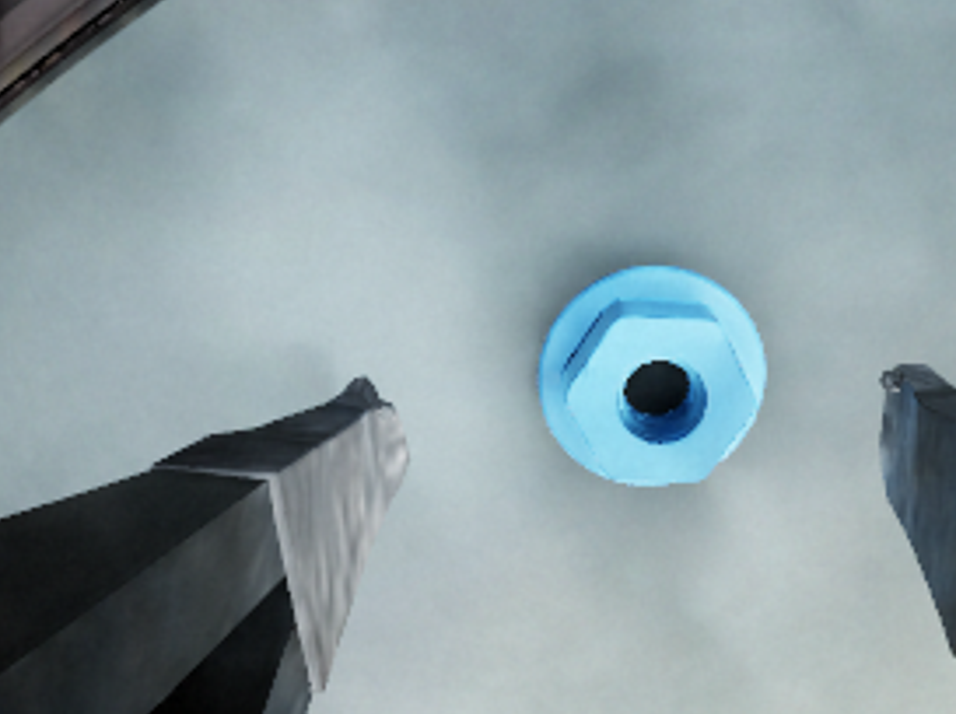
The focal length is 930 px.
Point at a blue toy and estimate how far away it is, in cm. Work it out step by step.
Location: (684, 309)
Endpoints: (540, 376), (766, 376)
Size in the image = 766 - 540 = 226 px
True size ≈ 3.4 cm
Depth = focal length × true size / size in the image = 930 × 3.4 / 226 = 14.0 cm
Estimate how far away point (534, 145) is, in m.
0.134
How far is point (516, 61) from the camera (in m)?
0.132
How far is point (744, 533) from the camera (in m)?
0.148
